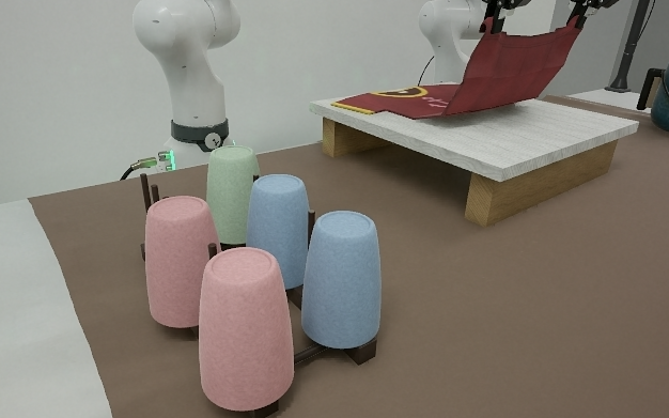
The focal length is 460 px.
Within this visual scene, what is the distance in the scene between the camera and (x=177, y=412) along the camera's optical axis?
38.1cm

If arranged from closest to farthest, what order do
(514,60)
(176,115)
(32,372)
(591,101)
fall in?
(32,372), (514,60), (176,115), (591,101)

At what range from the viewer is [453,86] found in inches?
43.80

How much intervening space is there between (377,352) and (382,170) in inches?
19.58

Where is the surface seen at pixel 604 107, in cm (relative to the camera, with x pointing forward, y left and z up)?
(144.8, -84.9, 32.0)

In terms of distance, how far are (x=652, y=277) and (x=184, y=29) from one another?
0.819 meters

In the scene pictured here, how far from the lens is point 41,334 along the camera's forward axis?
46.2 centimetres

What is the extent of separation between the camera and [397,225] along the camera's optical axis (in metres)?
0.693

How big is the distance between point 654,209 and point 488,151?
333 mm

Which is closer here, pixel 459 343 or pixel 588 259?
pixel 459 343

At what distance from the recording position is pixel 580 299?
538 mm

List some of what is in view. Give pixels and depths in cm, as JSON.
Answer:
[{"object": "board", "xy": [512, 164], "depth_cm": 63.7}, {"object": "dark teal cylinder", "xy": [659, 112], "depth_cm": 119.9}, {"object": "dark brown cup rack", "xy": [364, 356], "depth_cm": 43.2}]

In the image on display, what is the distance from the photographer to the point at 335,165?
915mm

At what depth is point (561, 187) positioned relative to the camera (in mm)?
810

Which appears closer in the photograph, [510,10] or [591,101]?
[510,10]

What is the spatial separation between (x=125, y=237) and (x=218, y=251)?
259 millimetres

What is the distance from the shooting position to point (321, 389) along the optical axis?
1.335ft

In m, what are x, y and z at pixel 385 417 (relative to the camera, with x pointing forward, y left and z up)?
(0.383, -0.042, -0.173)
